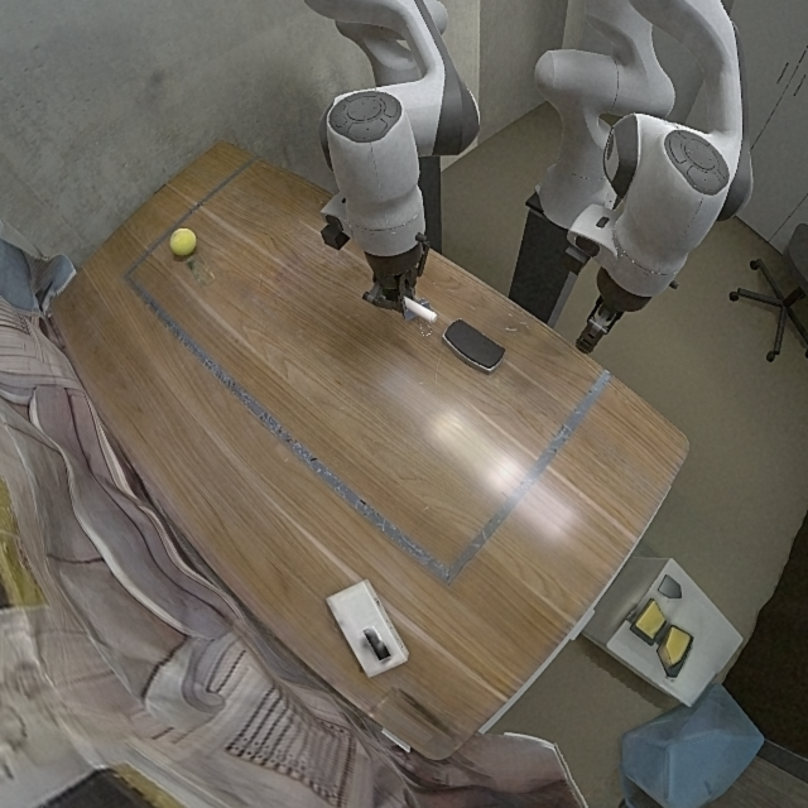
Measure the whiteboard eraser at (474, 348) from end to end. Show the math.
Actual size ≈ 11.4 cm
Edges: (445, 329), (499, 365)
Size in the image = √((499 − 445)² + (365 − 329)²) = 65 px
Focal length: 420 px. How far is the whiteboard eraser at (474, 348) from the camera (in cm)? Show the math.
Distance = focal length × actual size / size in the image = 420 × 11.4 / 65 = 73.7 cm
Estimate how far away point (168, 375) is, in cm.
78.1
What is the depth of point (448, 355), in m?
0.742
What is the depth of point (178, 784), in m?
0.205
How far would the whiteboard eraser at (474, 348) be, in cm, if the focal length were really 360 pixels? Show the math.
Distance = focal length × actual size / size in the image = 360 × 11.4 / 65 = 63.1 cm
